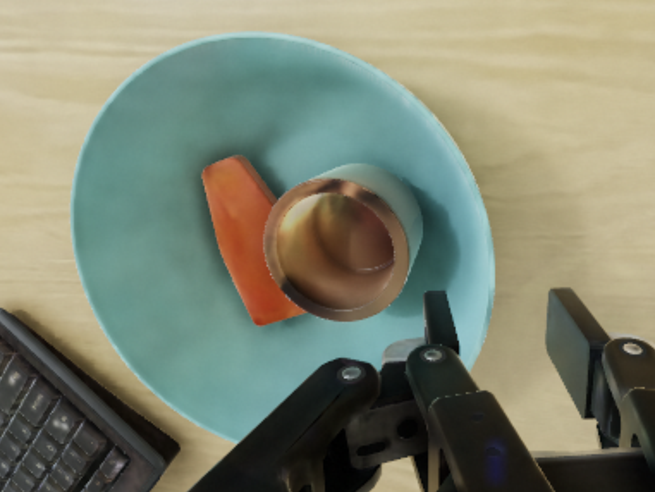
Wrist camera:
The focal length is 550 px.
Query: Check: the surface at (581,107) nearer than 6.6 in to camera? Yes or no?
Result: No
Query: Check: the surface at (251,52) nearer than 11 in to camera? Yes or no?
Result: Yes
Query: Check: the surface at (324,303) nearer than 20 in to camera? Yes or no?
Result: Yes
